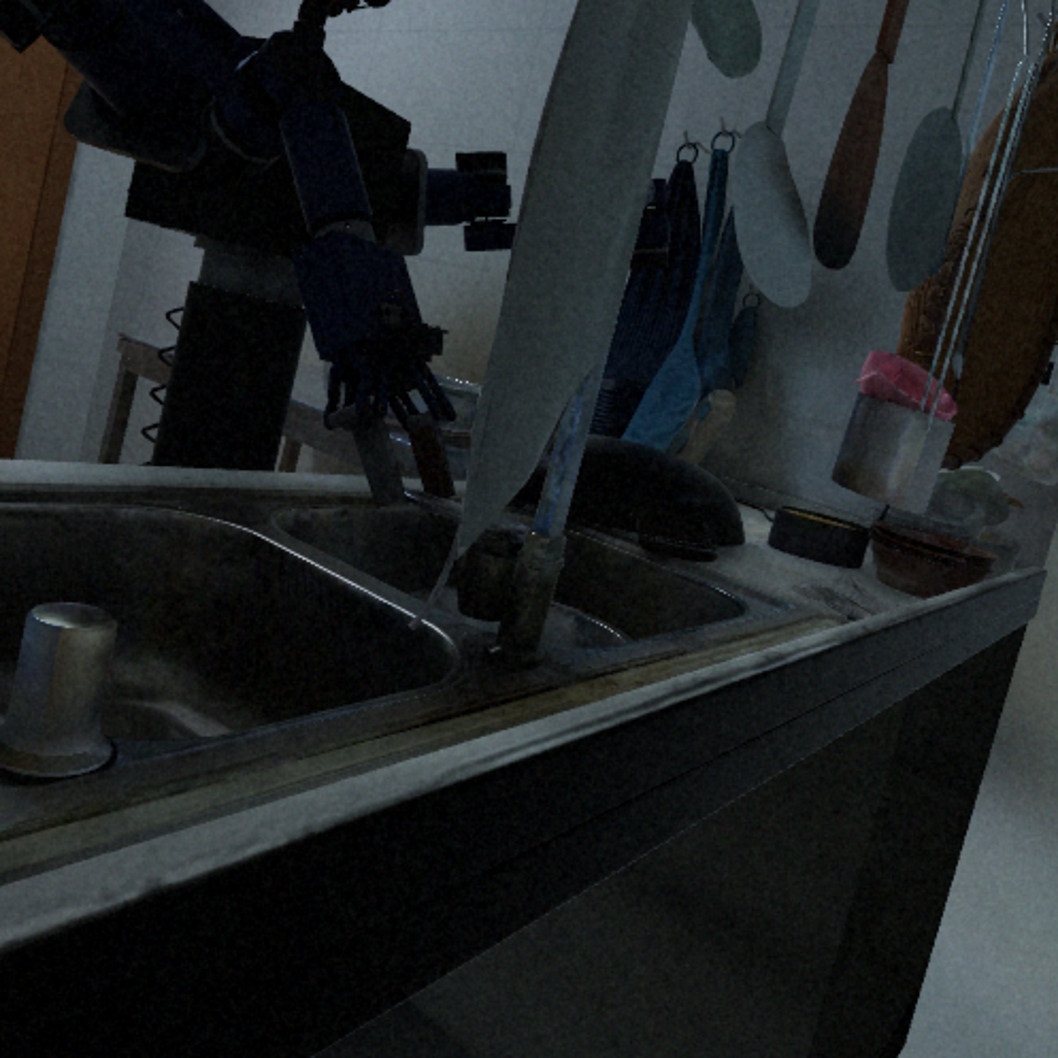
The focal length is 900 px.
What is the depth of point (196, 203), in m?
1.091
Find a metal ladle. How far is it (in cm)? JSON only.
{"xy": [714, 11], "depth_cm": 40.4}
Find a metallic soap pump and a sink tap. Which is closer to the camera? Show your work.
Metallic soap pump: pixel (50, 703), depth ~ 32.7 cm
Sink tap: pixel (509, 601), depth ~ 56.3 cm
Comparison: 32.7 < 56.3
Closer to the camera: metallic soap pump
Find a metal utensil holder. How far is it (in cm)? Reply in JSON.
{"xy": [893, 475], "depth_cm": 78.4}
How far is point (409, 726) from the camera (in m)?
0.432
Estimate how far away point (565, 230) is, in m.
0.312
